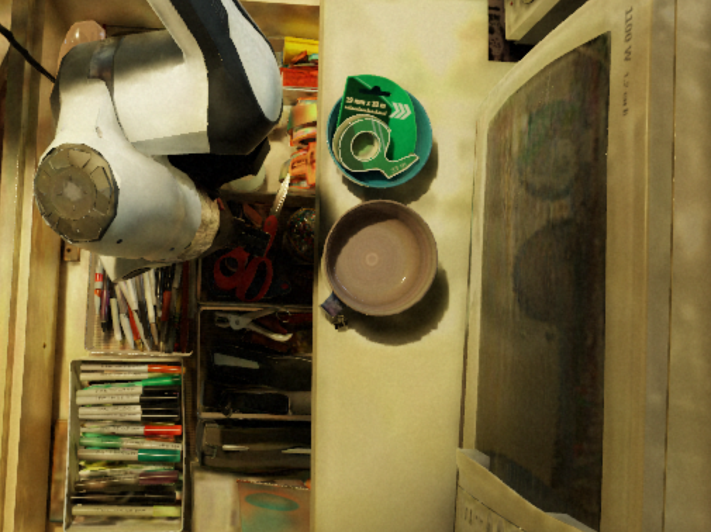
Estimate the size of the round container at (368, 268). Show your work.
Actual size ≈ 11.7 cm
Edges: (380, 200), (380, 316)
Size in the image = 316 - 200 = 116 px
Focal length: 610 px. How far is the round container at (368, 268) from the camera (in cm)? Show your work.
Distance from the camera = focal length × actual size / size in the image = 610 × 11.7 / 116 = 61.5 cm
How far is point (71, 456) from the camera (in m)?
0.80
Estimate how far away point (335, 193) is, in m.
0.70
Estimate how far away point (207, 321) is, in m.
0.87
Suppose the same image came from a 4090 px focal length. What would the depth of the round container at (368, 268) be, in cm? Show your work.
Distance from the camera = focal length × actual size / size in the image = 4090 × 11.7 / 116 = 412.5 cm
